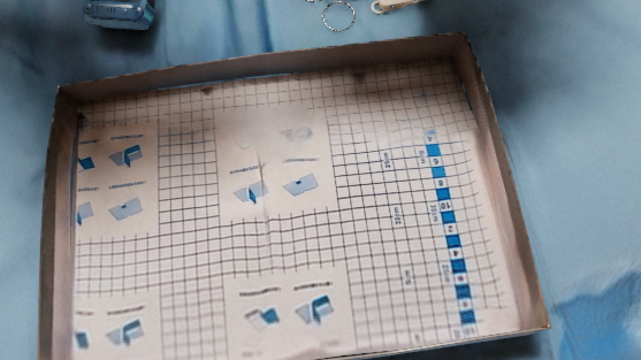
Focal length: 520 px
The white hair clip at pixel (394,1) appears at a camera distance of 47 centimeters.
Between the point at (616,269) and the point at (241,132), the one closer to the camera is the point at (616,269).
Relative to the camera, the light blue smartwatch at pixel (127,12) sits at a depth of 43 centimeters.
